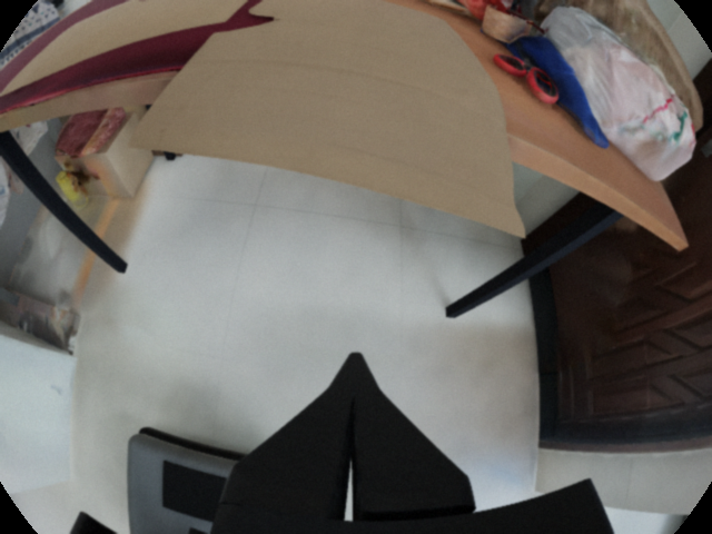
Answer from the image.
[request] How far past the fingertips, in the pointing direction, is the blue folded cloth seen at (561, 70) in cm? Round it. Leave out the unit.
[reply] 26
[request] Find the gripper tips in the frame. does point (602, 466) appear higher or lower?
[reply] lower
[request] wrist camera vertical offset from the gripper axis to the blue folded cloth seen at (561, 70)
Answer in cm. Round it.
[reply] up by 23
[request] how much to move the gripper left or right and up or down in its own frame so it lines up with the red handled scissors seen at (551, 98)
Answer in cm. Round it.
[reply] right by 22 / up by 17
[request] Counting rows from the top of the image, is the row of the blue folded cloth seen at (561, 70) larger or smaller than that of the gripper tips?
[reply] smaller
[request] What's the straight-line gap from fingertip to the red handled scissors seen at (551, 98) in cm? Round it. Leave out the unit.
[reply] 35
